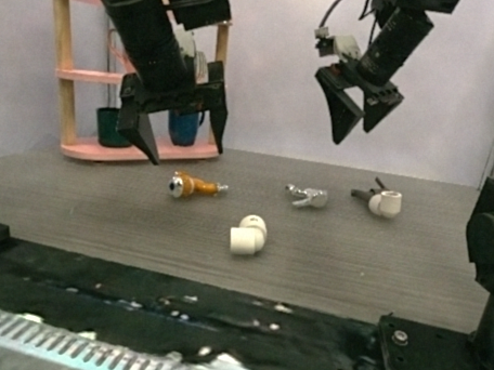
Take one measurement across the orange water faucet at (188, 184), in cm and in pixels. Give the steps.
True span ~ 9.6 cm
Endpoints: (167, 184), (219, 184)
Span in the image = 219 - 167 = 52 px
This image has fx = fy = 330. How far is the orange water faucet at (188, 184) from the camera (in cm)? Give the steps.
Distance = focal length * true span / span in the image = 330 * 9.6 / 52 = 60.9 cm
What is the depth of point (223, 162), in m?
0.874
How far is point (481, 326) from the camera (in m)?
0.260
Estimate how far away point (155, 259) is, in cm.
40.0
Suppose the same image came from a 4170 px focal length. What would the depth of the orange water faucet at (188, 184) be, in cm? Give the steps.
Distance = focal length * true span / span in the image = 4170 * 9.6 / 52 = 769.8 cm
